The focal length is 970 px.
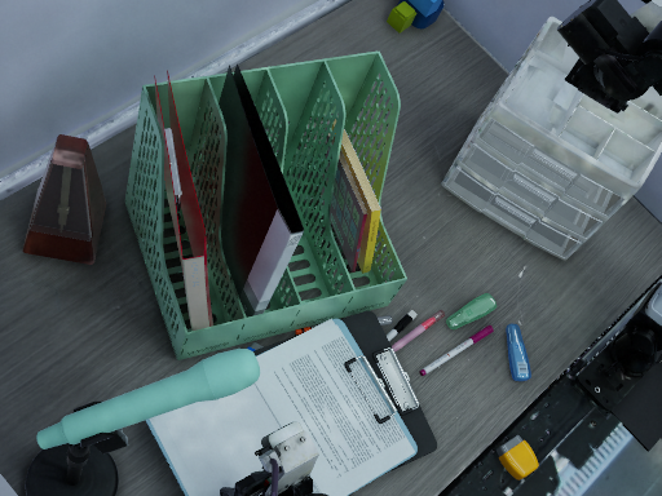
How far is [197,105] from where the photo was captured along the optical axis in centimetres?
124.7

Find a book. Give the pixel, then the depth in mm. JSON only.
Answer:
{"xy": [363, 189], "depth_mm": 1257}

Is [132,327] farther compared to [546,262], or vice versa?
[546,262]

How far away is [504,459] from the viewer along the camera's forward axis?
1348 millimetres

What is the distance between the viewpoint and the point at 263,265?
118.0 centimetres

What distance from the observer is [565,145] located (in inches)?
53.73

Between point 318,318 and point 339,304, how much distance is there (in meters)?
0.042

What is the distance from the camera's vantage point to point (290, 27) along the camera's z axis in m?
1.664

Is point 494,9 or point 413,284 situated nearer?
point 413,284

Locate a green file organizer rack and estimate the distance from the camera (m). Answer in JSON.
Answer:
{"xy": [303, 101], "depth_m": 1.333}

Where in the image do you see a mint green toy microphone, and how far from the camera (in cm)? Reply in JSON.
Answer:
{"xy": [239, 375], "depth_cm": 98.5}

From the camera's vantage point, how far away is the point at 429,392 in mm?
1388

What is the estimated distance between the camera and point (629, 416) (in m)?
1.445

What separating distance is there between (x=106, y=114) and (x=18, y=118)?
0.190 meters

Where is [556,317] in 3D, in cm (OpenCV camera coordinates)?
(34.8, 10.7, 150.4)

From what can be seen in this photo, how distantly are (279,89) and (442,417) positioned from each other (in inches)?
20.07

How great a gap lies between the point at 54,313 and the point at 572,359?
0.759 metres

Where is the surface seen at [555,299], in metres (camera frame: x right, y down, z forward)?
(0.350, 0.080, 1.519)

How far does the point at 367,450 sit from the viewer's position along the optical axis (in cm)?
130.3
